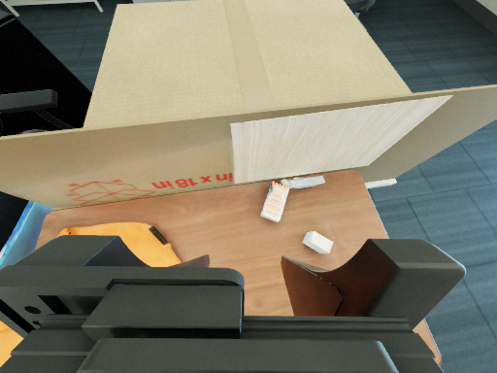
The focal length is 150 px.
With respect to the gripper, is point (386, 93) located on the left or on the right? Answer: right
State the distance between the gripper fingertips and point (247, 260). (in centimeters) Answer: 14.3
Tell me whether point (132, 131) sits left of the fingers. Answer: Yes.
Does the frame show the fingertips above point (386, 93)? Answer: No.
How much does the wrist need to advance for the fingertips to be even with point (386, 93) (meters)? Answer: 0.181
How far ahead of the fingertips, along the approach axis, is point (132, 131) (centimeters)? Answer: 8.6
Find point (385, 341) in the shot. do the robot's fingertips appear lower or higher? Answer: Higher.
